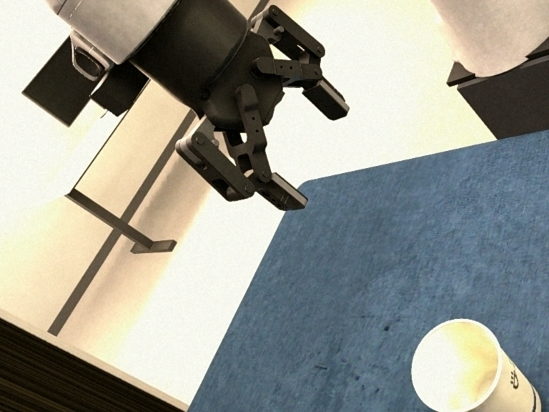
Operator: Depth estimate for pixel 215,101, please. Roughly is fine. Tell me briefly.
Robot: Along the camera's viewing axis, pixel 215,101 is 0.35 m out.
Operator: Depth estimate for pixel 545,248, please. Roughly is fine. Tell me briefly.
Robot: Along the camera's viewing axis, pixel 545,248 is 0.49 m out.
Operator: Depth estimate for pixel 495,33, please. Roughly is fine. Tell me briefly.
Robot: Along the camera's viewing axis, pixel 495,33 is 0.67 m out.
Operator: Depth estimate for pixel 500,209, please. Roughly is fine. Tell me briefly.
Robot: Along the camera's viewing axis, pixel 500,209 is 0.56 m out.
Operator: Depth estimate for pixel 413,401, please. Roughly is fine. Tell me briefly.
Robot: Along the camera's viewing axis, pixel 413,401 is 0.50 m out.
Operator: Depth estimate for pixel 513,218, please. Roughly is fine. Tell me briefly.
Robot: Along the camera's viewing axis, pixel 513,218 is 0.54 m out.
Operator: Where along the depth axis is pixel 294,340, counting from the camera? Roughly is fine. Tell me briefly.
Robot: The camera sees pixel 294,340 at a depth of 0.68 m.
